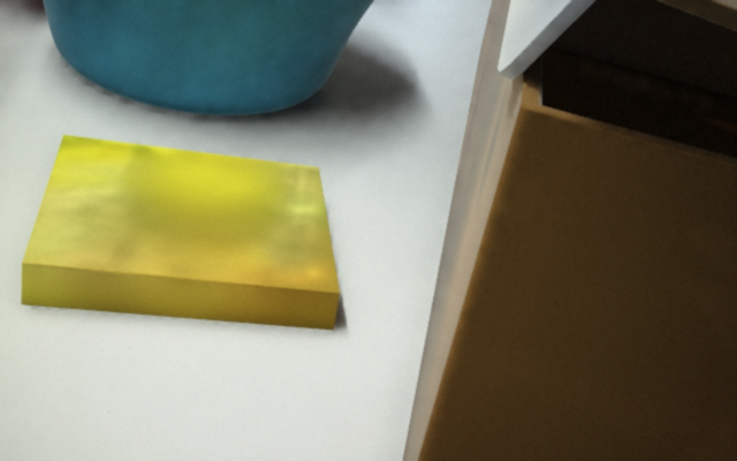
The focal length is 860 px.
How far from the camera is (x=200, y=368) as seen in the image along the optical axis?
0.238 meters

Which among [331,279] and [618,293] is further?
[331,279]

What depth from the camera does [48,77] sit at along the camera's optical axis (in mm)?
367

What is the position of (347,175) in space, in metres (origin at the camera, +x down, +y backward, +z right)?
(-0.022, -0.349, -0.009)

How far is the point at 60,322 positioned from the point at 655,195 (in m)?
0.176

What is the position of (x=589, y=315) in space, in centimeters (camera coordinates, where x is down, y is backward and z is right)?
(1.4, -13.9, 3.6)

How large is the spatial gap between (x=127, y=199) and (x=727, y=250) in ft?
0.646

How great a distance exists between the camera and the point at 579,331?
0.461ft

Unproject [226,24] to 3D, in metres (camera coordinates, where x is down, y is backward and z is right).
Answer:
(-0.079, -0.329, -0.055)

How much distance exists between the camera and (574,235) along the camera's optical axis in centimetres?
13.2

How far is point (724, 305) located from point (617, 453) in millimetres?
35

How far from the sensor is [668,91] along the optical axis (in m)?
0.495

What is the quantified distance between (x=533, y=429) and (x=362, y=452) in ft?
0.268

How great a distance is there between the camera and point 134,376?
230mm

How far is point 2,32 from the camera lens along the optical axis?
0.395m

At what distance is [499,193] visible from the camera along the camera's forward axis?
0.131 m

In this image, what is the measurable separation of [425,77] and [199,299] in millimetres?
244

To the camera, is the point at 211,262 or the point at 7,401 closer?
the point at 7,401

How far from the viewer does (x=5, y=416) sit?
0.210 meters

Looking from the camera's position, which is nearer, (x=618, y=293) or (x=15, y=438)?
(x=618, y=293)

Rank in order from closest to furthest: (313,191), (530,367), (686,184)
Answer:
(686,184) < (530,367) < (313,191)

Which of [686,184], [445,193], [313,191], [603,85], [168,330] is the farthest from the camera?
[603,85]

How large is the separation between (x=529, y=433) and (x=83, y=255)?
0.488 ft
